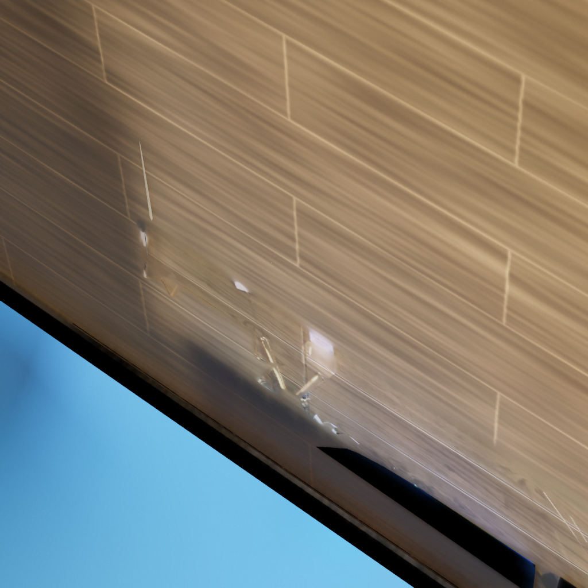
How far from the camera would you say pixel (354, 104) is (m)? 3.08
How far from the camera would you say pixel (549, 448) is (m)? 3.39
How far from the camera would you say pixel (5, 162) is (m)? 4.13
